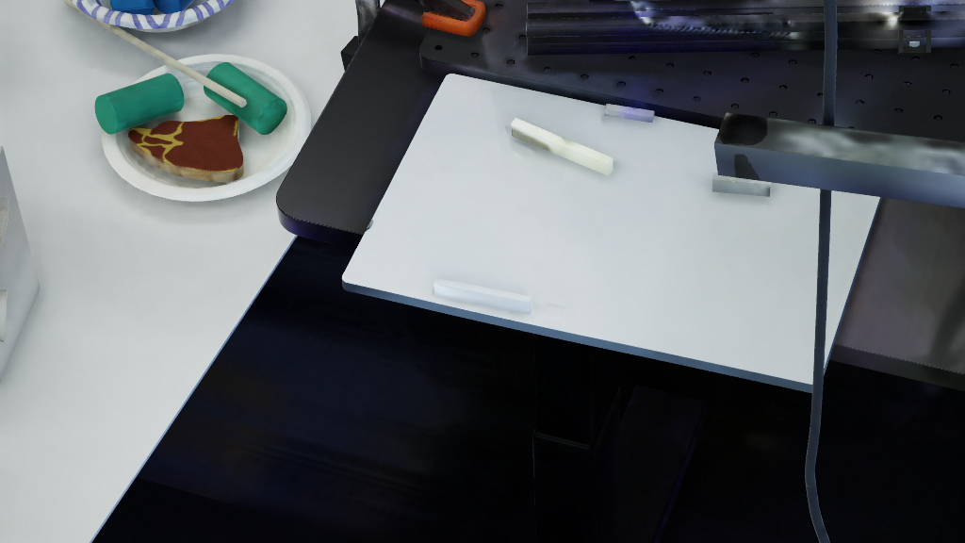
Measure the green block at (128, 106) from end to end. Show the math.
Physical size ≈ 6.5 cm
Edge pixels: (97, 117), (182, 89)
Size in the image = √((182 − 97)² + (117 − 89)²) = 89 px
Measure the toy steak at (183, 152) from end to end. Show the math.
Physical size ≈ 7.3 cm
Edge pixels: (140, 157), (240, 147)
Size in the image = √((240 − 140)² + (157 − 147)²) = 100 px
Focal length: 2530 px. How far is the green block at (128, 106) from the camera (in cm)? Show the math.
Distance = focal length × physical size ÷ size in the image = 2530 × 6.5 ÷ 89 = 184.8 cm
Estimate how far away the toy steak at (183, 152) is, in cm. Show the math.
Distance = focal length × physical size ÷ size in the image = 2530 × 7.3 ÷ 100 = 184.7 cm
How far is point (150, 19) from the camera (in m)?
1.89
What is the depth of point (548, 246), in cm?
156.0
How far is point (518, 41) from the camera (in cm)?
168.1
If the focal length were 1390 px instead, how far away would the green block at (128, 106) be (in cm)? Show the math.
Distance = focal length × physical size ÷ size in the image = 1390 × 6.5 ÷ 89 = 101.5 cm
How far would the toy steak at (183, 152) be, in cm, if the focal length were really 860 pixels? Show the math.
Distance = focal length × physical size ÷ size in the image = 860 × 7.3 ÷ 100 = 62.8 cm
